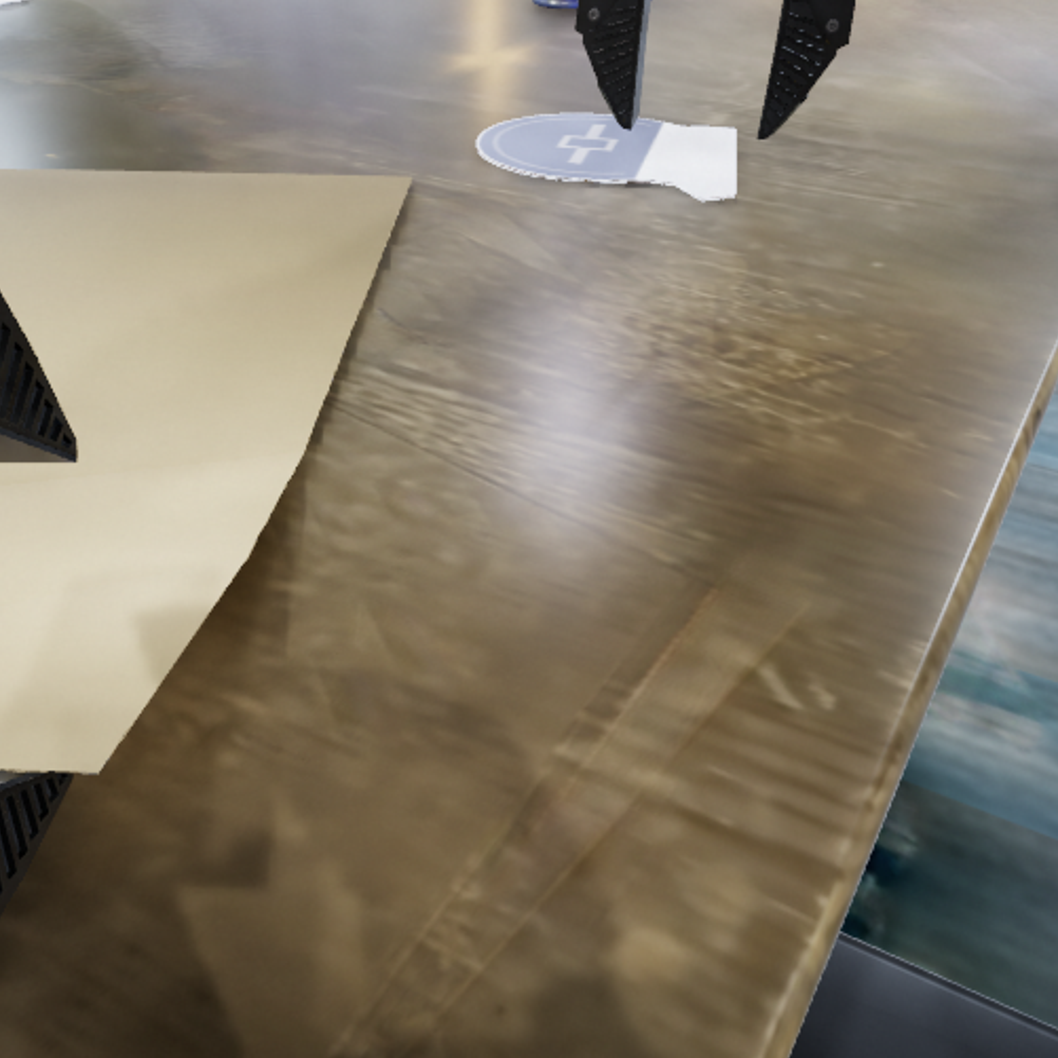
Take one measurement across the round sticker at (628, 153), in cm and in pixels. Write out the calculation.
Actual size: about 12.8 cm
Edges: (477, 137), (736, 166)
Size in pixels = sqrt((736 - 477)^2 + (166 - 137)^2) = 261 px
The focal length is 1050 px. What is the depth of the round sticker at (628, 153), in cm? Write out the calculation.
Depth = focal length * actual size / size in pixels = 1050 * 12.8 / 261 = 51.5 cm
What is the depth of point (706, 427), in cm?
31.3
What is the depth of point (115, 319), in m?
0.368
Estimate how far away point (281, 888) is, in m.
0.191
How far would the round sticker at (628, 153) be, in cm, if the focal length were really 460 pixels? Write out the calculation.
Depth = focal length * actual size / size in pixels = 460 * 12.8 / 261 = 22.6 cm
